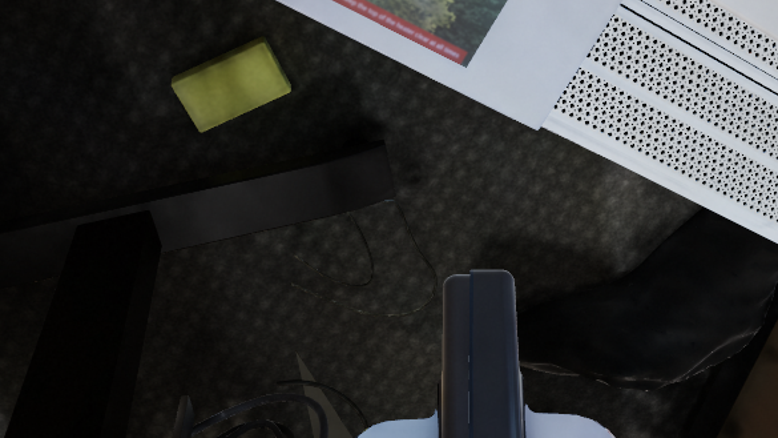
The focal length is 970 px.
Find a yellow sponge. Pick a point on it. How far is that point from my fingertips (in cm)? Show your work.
Where the fingertips would meet: pixel (477, 317), depth ~ 15.8 cm
Yellow sponge: pixel (208, 96), depth ~ 108.8 cm
Ahead = object depth - fingertip depth = 108.8 - 15.8 = 93.0 cm
Right of the fingertips ~ -28.5 cm
Down from the fingertips ~ -5.7 cm
Distance = sqrt(ahead**2 + right**2 + down**2) = sqrt(93.0**2 + (-28.5)**2 + (-5.7)**2) = 97.4 cm
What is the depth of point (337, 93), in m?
1.138
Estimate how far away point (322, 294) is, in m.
1.251
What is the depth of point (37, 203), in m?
1.130
